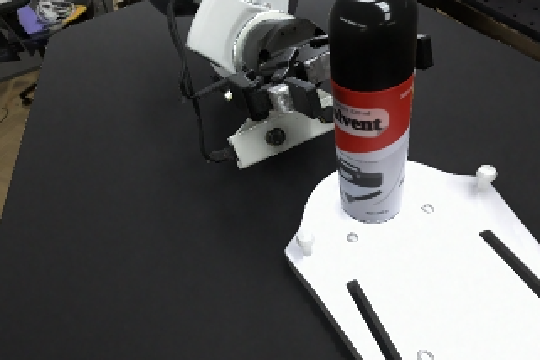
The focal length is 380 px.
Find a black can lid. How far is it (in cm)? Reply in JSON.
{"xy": [367, 26], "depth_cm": 20.8}
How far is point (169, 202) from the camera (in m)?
0.433
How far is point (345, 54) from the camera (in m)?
0.225
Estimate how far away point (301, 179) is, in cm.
41.1
